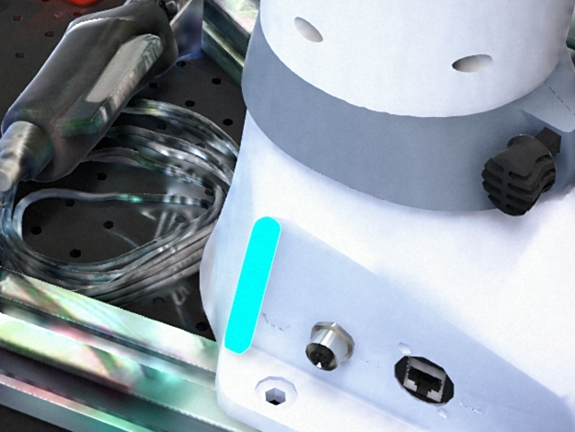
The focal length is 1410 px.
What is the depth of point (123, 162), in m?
0.715
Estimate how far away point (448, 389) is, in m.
0.512
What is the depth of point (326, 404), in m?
0.541
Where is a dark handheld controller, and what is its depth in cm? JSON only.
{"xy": [64, 96], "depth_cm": 67.0}
